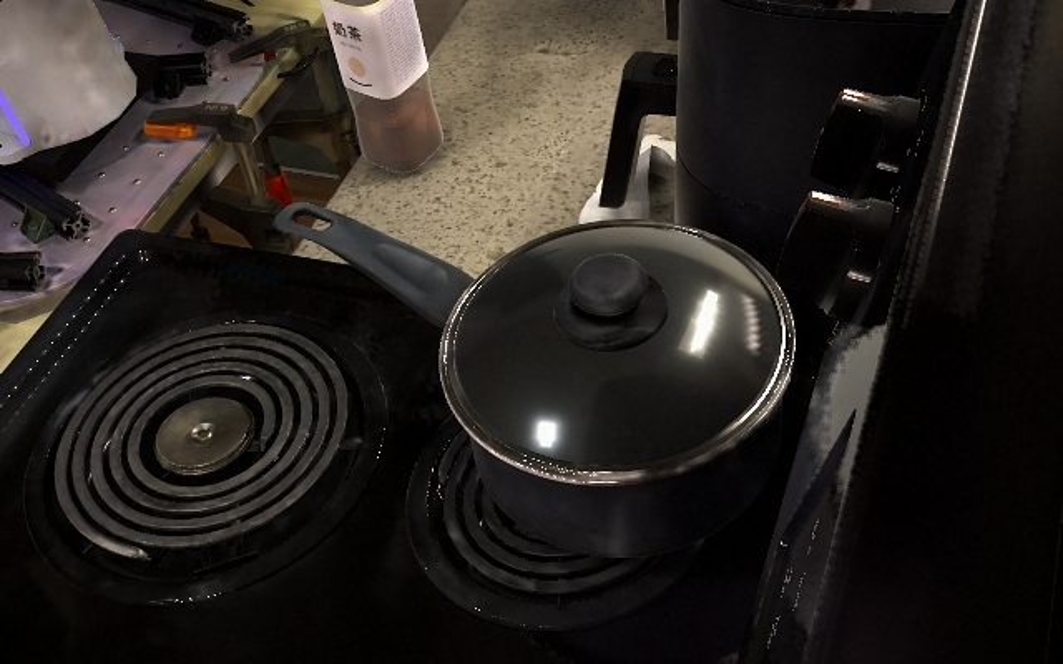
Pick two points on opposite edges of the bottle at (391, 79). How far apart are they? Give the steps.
True span: about 6.7 cm
Edge pixels: (347, 91), (428, 69)
Span in pixels = sqrt((428 - 347)^2 + (91 - 69)^2) = 84 px
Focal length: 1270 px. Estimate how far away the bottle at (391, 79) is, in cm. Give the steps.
Distance from the camera = focal length * true span / span in pixels = 1270 * 6.7 / 84 = 101.3 cm
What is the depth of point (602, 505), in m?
0.655
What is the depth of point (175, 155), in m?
1.185
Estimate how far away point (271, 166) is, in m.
1.388
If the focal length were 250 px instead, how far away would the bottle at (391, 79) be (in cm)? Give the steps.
Distance from the camera = focal length * true span / span in pixels = 250 * 6.7 / 84 = 19.9 cm
